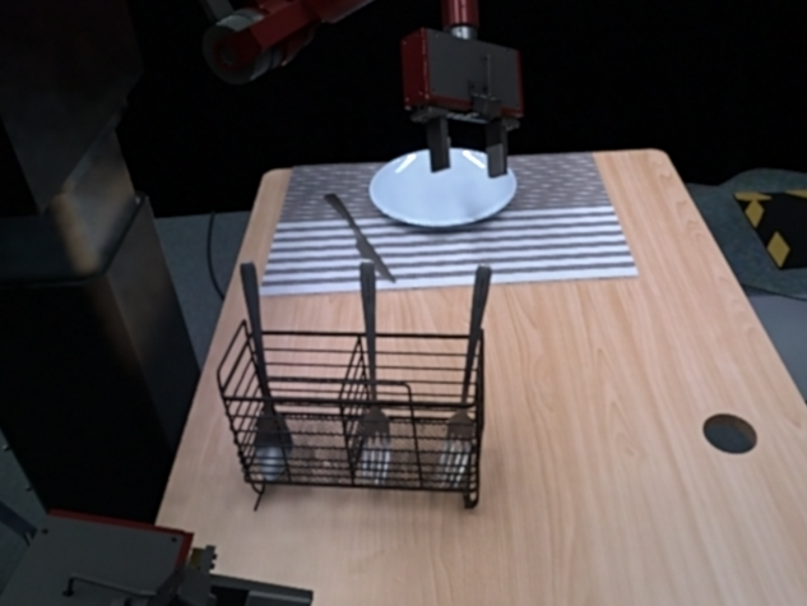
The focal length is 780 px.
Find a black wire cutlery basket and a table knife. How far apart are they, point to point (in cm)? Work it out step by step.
Black wire cutlery basket: at (477, 411), depth ≈ 59.8 cm
Table knife: at (372, 255), depth ≈ 96.1 cm
Gap in the image plane ≈ 17.0 cm
Depth gap = 96.1 - 59.8 = 36.3 cm
Distance = √(gap in the image plane² + depth gap²) = √(17.0² + 36.3²) = 40.1 cm
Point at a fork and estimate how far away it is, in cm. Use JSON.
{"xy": [483, 273], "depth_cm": 64.0}
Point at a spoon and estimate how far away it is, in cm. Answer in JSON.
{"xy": [253, 311], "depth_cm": 66.1}
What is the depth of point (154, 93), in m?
2.018
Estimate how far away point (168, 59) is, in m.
1.986
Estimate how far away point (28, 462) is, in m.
0.833
